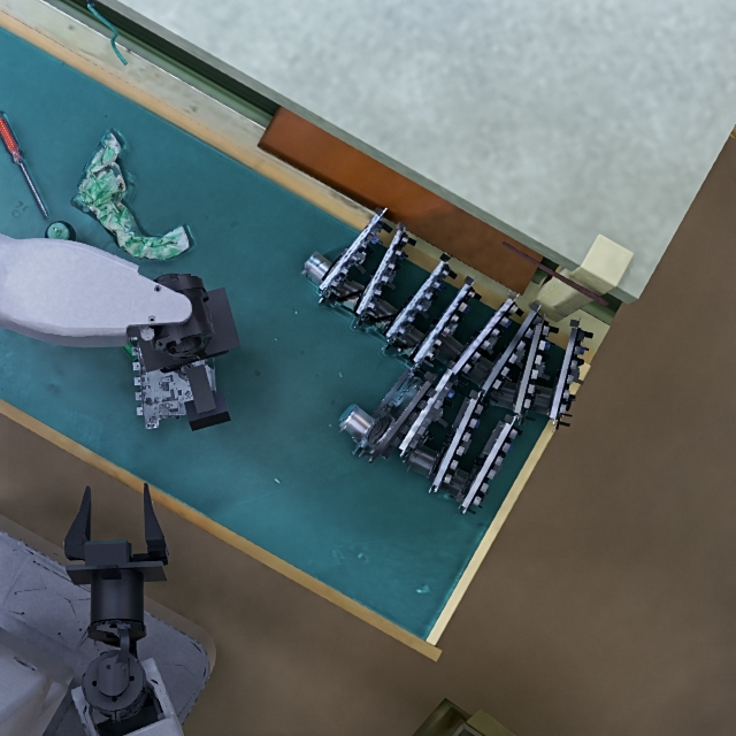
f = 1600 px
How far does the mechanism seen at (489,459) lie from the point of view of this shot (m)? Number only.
1.76
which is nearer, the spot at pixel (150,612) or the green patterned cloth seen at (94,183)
green patterned cloth seen at (94,183)
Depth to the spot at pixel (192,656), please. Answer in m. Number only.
2.31
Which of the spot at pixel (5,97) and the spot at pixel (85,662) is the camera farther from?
spot at pixel (85,662)
